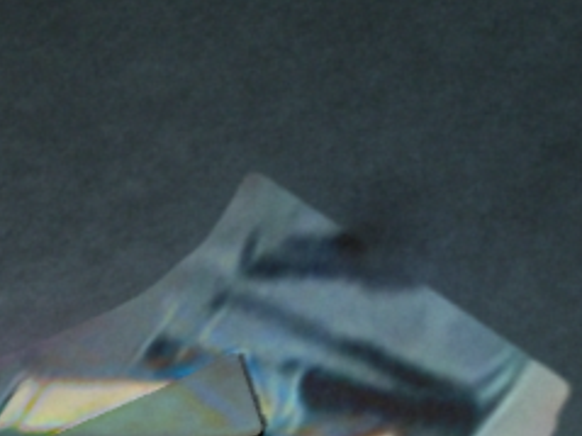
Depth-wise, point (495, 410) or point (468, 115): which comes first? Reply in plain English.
I'd say point (495, 410).
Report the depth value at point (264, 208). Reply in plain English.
Roughly 872 mm.
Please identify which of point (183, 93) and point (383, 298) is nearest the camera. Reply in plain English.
Point (383, 298) sits closer.
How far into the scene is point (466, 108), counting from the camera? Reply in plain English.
881 mm, roughly.
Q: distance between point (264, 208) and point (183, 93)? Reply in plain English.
That's roughly 95 mm.
